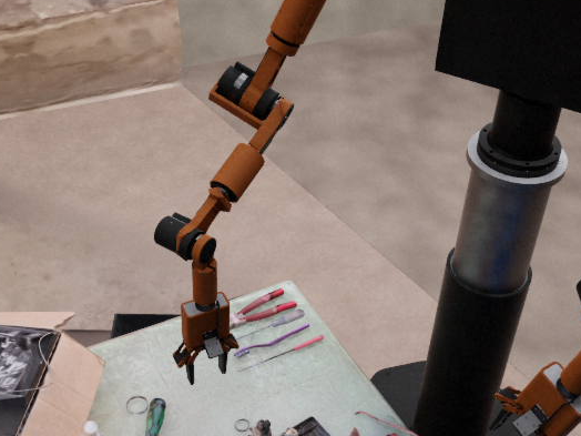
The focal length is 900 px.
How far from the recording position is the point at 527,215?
59.44 inches

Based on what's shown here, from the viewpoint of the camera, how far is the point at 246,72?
1634 millimetres

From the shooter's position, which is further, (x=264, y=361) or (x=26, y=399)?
(x=264, y=361)

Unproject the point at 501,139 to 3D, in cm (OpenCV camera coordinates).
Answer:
(34.1, -12.7, 145.2)

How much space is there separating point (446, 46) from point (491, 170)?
233 mm

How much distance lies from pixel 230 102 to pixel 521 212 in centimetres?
54.9

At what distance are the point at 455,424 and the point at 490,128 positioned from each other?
66.6cm

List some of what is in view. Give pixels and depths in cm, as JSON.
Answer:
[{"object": "red handled pliers", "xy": [234, 320], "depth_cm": 192.5}]

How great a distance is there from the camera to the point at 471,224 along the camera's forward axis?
1564mm

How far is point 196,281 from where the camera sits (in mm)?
1544

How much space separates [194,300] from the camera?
5.189ft

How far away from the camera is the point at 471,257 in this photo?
1597mm

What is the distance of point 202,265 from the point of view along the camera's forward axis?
1.520 m

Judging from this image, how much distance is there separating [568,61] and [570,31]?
0.150ft

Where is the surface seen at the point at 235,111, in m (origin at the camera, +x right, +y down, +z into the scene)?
(-0.100, -0.195, 1.631)

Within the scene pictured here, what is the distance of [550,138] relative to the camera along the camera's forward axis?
4.735 ft

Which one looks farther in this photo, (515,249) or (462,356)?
(462,356)

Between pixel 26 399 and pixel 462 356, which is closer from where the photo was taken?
pixel 26 399
